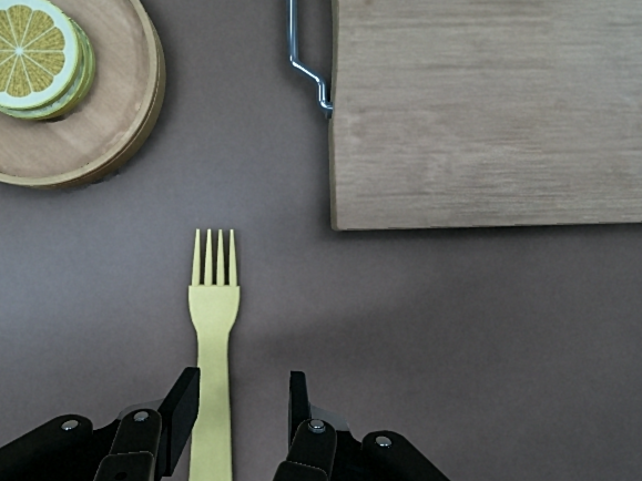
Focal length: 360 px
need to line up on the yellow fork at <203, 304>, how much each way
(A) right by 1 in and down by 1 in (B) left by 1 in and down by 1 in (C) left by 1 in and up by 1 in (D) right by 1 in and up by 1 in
C
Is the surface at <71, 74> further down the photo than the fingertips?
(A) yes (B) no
B
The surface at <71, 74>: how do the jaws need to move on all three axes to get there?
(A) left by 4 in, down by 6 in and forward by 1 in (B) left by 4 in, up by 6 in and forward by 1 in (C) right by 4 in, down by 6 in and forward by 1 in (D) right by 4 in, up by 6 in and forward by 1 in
B
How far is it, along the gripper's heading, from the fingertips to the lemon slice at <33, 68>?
1 in
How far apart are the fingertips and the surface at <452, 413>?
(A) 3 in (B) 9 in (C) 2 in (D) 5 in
D
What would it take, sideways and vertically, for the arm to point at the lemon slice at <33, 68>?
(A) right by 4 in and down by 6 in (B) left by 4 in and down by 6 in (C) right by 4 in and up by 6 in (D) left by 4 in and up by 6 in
D
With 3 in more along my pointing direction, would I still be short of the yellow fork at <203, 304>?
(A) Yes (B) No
B
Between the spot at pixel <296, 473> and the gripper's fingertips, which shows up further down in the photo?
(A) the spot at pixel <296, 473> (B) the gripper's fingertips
A
